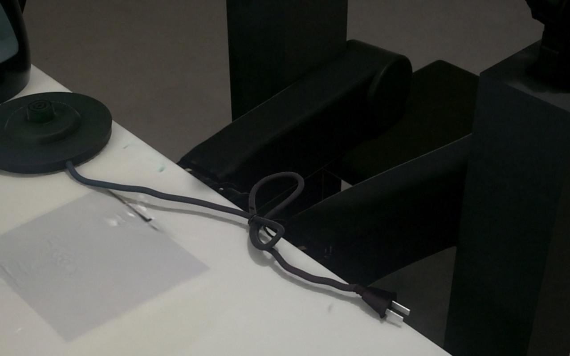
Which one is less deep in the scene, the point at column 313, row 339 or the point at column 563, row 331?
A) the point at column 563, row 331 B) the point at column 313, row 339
B)
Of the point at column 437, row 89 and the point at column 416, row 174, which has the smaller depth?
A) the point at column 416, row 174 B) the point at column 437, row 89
A)
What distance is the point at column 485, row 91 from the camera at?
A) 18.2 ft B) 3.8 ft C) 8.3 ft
B)
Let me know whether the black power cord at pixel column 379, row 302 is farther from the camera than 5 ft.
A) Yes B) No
B)
